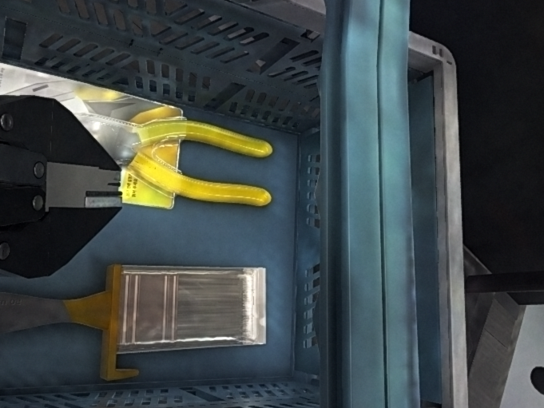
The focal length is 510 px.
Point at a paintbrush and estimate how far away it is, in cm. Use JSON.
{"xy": [240, 299], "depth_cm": 33.4}
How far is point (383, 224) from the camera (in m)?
0.08
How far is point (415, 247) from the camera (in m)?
0.27
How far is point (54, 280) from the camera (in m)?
0.29
